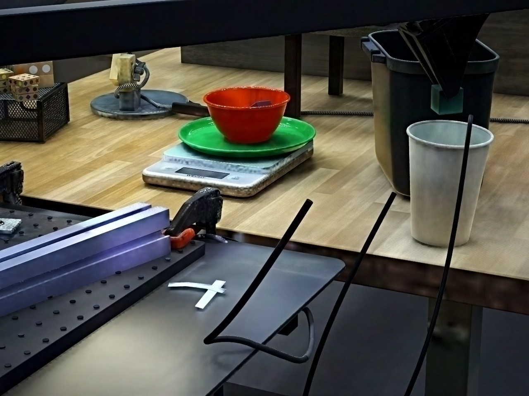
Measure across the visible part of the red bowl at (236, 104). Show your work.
Physical size ~ 9.2 cm
Opposite edges: (209, 114), (283, 114)
Apparent size = 283 - 209 = 74 px
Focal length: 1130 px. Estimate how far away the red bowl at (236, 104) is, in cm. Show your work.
Distance = focal length * physical size / apparent size = 1130 * 9.2 / 74 = 140.5 cm
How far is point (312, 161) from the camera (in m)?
1.457
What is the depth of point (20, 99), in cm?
152.1
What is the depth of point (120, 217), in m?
1.103
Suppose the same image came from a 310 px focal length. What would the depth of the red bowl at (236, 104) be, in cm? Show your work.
Distance = focal length * physical size / apparent size = 310 * 9.2 / 74 = 38.5 cm
